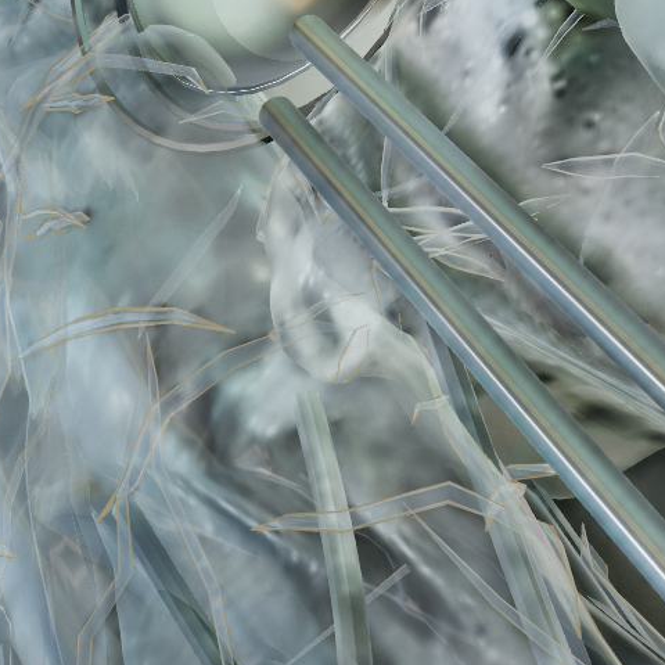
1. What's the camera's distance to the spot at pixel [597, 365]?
41.6 centimeters
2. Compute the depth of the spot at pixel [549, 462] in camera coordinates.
39.4 centimeters
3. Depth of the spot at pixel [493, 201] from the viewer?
43.3 centimeters
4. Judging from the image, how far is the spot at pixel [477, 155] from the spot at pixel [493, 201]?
2.9 centimeters
